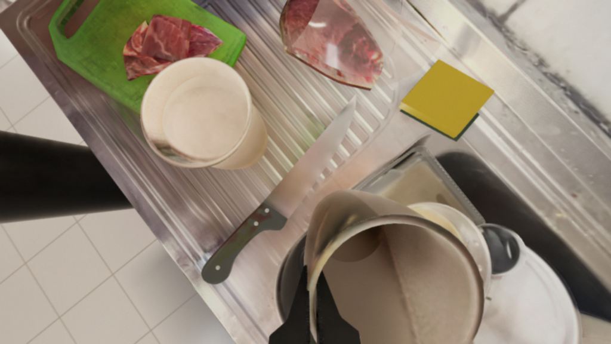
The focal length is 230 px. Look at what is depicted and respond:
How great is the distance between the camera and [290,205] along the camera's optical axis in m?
0.337

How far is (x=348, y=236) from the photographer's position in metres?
0.090

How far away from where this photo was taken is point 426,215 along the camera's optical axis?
1.119 ft

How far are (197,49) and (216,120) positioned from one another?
178mm

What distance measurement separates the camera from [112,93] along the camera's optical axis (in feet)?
1.190

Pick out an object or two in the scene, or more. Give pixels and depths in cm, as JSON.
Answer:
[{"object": "cream-white container", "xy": [187, 125], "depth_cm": 25.0}, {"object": "red raw meat slice", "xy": [135, 60], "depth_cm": 35.5}, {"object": "clear plastic meat bag", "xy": [378, 47], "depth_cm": 31.6}, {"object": "knife", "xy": [273, 208], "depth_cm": 33.7}]

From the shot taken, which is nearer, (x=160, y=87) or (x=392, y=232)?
(x=392, y=232)

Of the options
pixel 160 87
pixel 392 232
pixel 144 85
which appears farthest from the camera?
pixel 144 85

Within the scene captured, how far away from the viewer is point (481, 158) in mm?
344

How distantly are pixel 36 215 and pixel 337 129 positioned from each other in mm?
460

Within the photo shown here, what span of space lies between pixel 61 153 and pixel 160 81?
0.269 metres

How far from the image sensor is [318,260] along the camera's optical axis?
0.092 m

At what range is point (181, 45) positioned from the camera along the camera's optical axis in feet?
1.119

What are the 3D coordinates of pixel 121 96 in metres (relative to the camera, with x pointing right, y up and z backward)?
(-0.286, 0.117, -0.362)

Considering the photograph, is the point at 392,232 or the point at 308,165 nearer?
the point at 392,232

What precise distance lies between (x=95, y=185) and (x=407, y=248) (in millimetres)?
497

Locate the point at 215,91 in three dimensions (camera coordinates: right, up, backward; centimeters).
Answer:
(-9.7, 8.7, -25.2)

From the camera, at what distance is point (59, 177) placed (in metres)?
0.344
